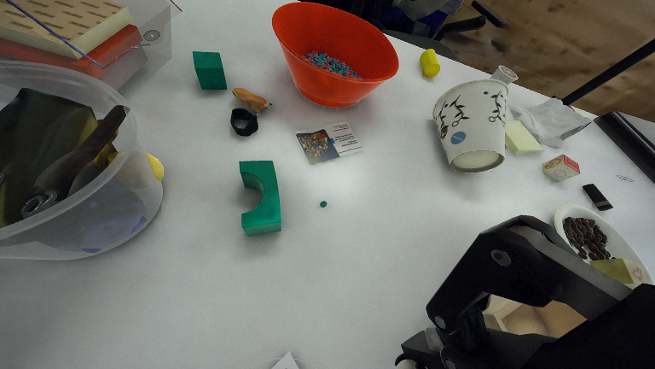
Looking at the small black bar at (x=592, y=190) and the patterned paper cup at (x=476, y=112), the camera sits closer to the patterned paper cup.
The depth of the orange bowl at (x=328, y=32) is 311 mm.
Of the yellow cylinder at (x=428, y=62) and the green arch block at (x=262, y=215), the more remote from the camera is the yellow cylinder.
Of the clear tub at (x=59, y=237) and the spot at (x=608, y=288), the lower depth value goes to the spot at (x=608, y=288).
